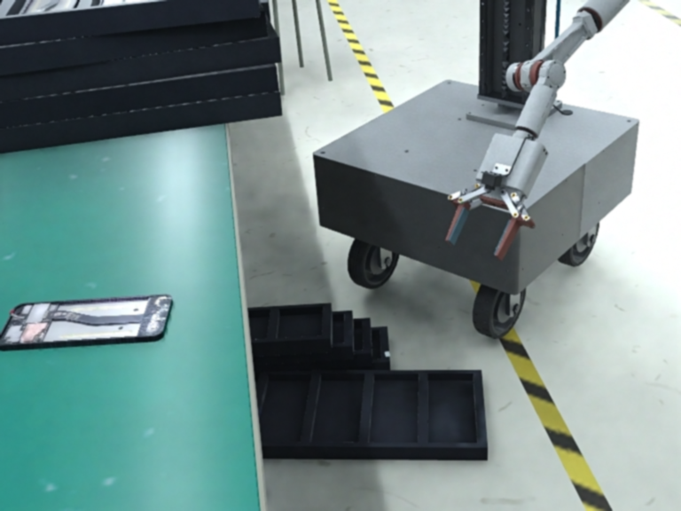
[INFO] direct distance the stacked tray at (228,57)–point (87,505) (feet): 2.6
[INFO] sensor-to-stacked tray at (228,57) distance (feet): 4.3
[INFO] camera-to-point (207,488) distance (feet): 2.3
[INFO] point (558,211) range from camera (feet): 6.3
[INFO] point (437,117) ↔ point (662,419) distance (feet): 2.9
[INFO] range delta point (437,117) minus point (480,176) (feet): 2.7
